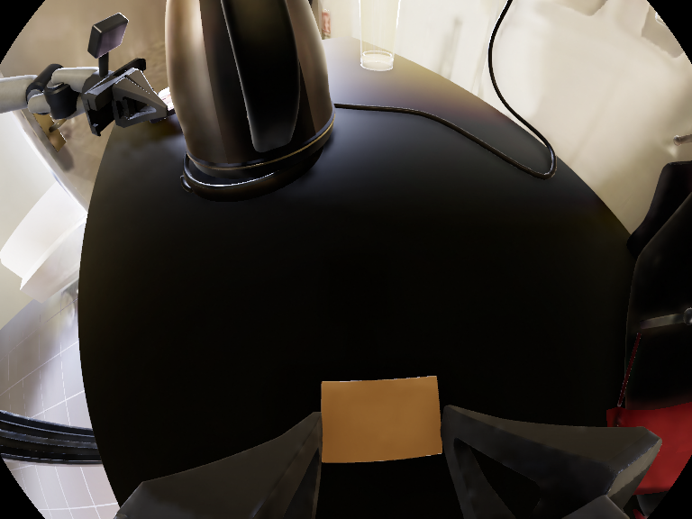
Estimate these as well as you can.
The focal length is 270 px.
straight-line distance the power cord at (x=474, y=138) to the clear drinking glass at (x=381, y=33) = 23.6 centimeters
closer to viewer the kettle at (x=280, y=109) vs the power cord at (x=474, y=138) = the kettle
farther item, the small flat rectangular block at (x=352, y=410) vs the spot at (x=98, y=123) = the spot at (x=98, y=123)
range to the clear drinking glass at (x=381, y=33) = 31.9 centimeters
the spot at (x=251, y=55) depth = 9.3 centimeters
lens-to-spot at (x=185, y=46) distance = 12.1 centimeters
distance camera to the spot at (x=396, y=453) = 8.6 centimeters
